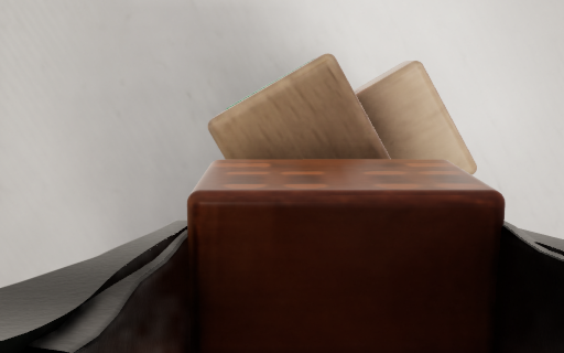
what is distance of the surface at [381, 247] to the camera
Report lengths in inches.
Approximately 3.6 inches.

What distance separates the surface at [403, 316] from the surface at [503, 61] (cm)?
I'd say 17.4 centimetres.

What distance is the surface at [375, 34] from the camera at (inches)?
Depth: 9.5 inches.

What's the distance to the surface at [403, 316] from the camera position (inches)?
I'd say 3.7 inches.

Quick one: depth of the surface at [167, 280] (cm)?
7.9 centimetres, roughly.

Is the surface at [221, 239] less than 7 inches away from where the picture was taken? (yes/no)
yes

